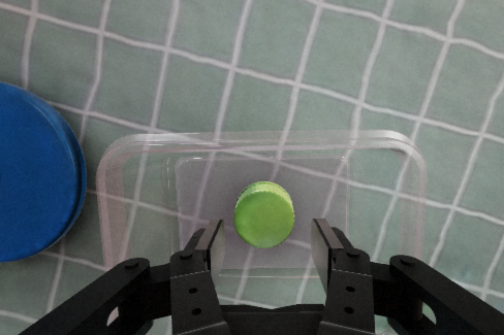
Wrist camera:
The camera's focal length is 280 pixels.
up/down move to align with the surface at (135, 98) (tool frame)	7.6 cm up
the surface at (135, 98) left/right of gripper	left
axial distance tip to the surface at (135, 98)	2.8 cm
